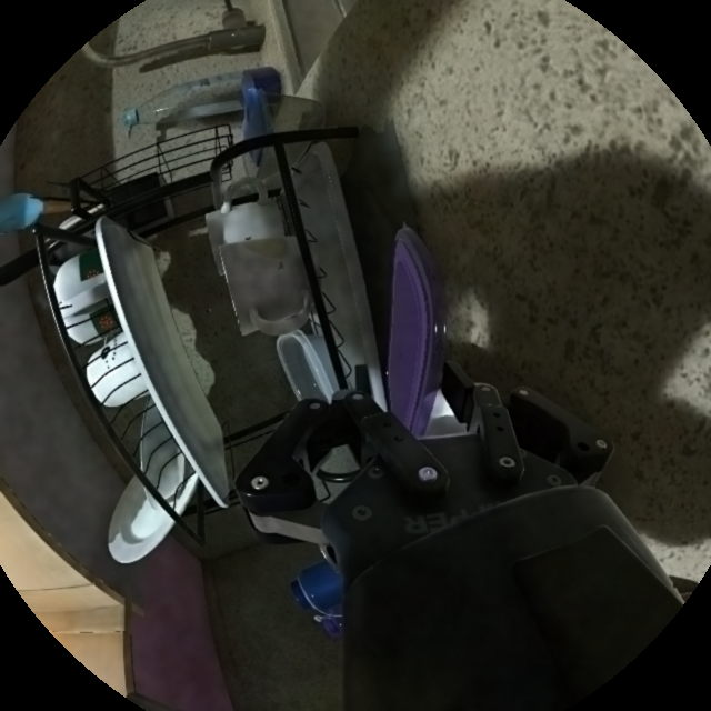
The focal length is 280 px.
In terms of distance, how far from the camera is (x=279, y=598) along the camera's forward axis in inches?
19.55

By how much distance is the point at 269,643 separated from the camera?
0.379m

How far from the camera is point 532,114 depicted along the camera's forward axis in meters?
0.093

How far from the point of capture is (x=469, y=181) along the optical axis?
0.157 m

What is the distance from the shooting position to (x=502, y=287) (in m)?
0.173

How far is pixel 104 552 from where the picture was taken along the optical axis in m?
0.272

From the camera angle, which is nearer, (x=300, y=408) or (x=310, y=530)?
(x=310, y=530)

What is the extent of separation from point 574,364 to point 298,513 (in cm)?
17.0

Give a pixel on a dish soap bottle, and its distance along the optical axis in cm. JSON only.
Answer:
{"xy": [179, 107], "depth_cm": 26.2}

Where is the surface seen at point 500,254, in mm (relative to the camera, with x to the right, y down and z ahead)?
(96, -67, 164)

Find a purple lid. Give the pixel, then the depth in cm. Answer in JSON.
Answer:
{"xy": [411, 330], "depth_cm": 19.0}

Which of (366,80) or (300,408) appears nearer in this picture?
(300,408)

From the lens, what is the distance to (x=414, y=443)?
0.085 metres

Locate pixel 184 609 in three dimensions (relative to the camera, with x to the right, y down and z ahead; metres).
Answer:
(-0.388, 0.578, 0.376)

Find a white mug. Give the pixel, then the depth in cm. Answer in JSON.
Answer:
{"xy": [279, 271], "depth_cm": 26.5}

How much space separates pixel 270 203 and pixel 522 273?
0.344 m

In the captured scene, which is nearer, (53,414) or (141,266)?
(141,266)

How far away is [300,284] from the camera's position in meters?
0.282

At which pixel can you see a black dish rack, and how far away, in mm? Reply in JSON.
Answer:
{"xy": [151, 212], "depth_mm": 304}

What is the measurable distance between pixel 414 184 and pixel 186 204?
42.2 centimetres

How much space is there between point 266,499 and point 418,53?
0.281 meters
